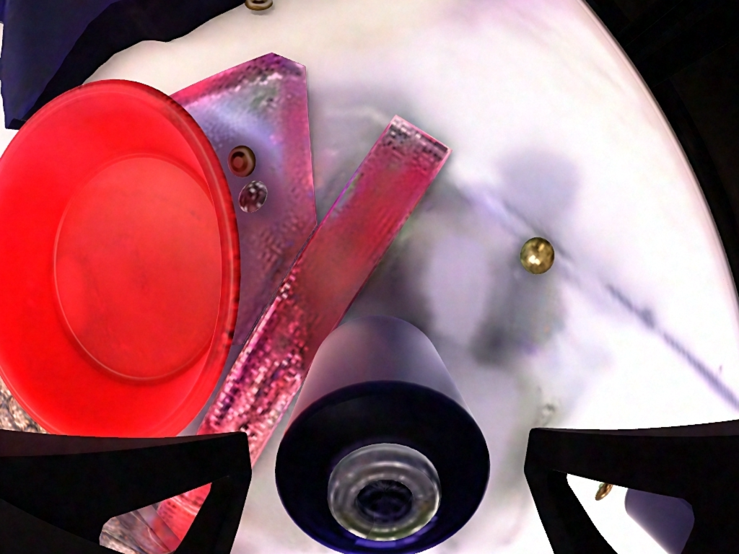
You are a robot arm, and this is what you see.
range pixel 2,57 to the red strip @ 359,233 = 9.9 inches
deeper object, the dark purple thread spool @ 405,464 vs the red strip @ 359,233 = the red strip
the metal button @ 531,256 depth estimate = 6.3 inches
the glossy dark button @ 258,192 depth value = 6.1 inches
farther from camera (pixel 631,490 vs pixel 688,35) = pixel 688,35
